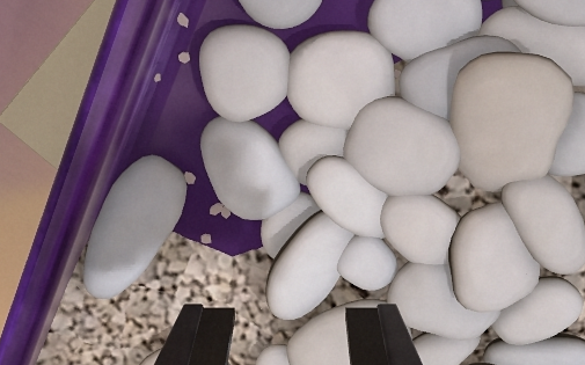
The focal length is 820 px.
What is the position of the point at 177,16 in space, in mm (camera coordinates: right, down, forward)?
(-32, -47, 233)

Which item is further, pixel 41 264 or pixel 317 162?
pixel 317 162

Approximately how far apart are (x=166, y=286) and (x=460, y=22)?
0.402 ft

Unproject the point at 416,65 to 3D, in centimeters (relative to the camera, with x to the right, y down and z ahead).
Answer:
(3.5, -3.3, 22.9)

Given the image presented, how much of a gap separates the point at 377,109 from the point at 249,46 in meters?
0.040

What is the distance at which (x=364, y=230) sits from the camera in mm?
244

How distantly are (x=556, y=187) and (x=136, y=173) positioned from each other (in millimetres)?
122

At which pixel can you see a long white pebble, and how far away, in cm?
[148, 202], 24.7 cm

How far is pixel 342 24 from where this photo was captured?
0.779ft

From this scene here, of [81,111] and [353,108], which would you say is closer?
[81,111]

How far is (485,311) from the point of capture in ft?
0.779

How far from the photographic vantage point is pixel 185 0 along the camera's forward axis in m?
0.232

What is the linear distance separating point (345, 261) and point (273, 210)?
2.7 cm

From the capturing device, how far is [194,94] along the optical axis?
0.245 m

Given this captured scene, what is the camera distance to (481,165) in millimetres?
230

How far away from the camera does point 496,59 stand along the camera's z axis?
21.4 centimetres

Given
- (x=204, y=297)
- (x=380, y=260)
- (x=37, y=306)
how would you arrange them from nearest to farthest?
(x=37, y=306), (x=380, y=260), (x=204, y=297)

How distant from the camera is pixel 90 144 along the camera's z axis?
0.663 feet
